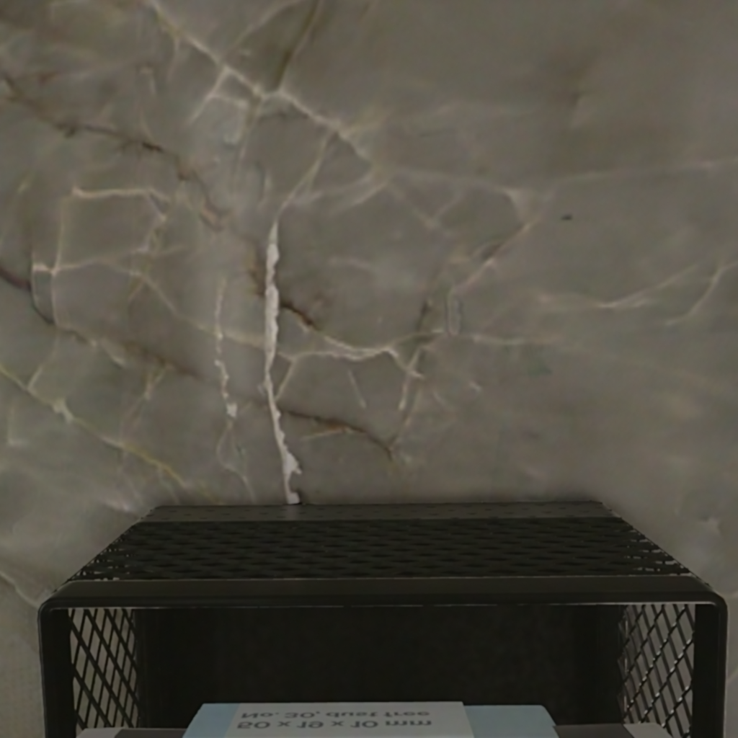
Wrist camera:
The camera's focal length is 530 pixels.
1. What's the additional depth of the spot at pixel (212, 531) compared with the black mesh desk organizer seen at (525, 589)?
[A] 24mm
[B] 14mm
[A]
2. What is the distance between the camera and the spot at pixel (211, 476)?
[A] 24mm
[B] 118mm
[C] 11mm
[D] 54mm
[B]
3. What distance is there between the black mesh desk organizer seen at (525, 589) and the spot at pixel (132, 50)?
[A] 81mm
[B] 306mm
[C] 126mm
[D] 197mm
[C]
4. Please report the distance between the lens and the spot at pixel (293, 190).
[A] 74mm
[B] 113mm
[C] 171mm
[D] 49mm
[B]
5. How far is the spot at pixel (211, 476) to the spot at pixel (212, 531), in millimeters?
18mm.
